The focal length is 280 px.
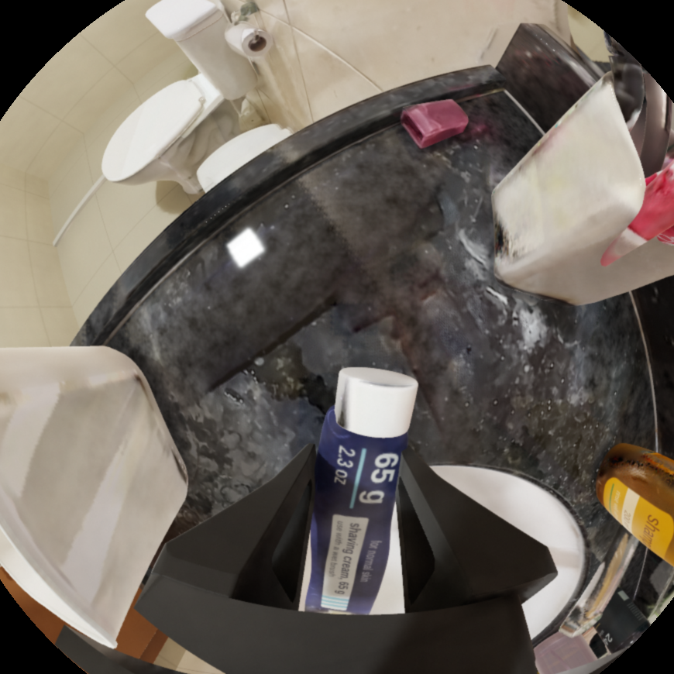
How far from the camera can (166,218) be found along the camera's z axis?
1.04m

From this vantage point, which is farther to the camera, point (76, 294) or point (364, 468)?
point (76, 294)

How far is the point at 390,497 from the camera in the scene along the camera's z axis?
0.327ft

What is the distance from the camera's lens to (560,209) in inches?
2.64

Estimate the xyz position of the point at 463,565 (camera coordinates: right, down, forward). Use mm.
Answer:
(22, 39, 34)

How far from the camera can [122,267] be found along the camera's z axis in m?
1.07

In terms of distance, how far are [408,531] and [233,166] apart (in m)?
0.87

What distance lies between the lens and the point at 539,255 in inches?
3.26

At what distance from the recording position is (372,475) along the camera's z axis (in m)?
0.09

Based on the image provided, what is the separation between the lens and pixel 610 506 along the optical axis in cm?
10.2

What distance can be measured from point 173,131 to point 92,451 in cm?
95.6

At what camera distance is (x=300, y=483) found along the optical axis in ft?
0.27

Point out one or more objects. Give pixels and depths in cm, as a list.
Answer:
- white toothbrush cup (550, 248): 7.6 cm
- amber shampoo bottle (625, 475): 9.4 cm
- white toilet lid (175, 101): 60.7 cm
- red toothbrush (626, 240): 4.6 cm

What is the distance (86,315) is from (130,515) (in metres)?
1.64

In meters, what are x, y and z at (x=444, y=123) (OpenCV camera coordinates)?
(0.053, -0.108, 0.108)

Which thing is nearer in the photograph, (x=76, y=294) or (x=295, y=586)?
(x=295, y=586)

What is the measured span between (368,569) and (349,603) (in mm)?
36

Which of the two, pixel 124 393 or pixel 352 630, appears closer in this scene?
pixel 352 630
